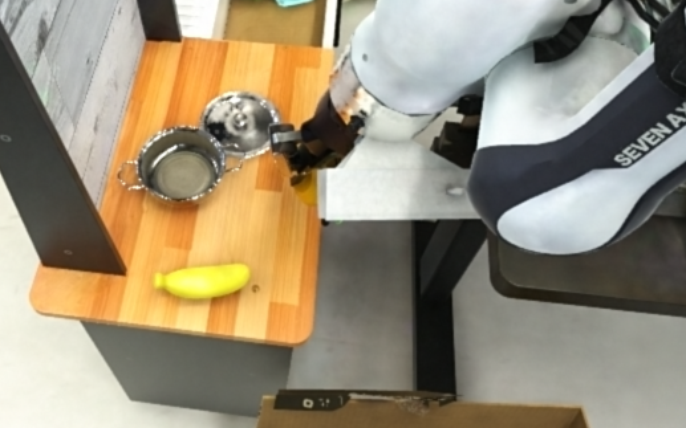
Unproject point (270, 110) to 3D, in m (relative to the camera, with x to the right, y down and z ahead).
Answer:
(-0.090, -0.125, 0.804)

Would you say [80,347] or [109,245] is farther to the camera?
[80,347]

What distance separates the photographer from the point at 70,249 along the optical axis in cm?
63.1

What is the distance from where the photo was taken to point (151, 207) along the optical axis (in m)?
0.723

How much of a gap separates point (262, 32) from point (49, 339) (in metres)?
0.702

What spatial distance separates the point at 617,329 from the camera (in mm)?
1355

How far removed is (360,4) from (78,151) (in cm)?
120.6

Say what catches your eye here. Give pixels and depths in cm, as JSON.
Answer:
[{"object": "silver pot", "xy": [185, 175], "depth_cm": 74.6}]

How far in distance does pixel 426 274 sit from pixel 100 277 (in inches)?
27.81

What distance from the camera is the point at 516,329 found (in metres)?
1.330

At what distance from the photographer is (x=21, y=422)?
1.125m

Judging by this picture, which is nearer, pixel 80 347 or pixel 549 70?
pixel 549 70

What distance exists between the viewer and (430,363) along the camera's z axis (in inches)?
48.64

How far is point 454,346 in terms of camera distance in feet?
4.259

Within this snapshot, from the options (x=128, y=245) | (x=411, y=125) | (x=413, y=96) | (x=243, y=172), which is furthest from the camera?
(x=243, y=172)

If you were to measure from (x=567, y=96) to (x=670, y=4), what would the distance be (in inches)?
15.32

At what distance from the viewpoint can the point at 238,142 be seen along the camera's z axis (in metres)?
0.775

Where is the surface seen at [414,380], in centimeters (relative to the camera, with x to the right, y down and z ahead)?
(12.0, 29.6, 123.6)
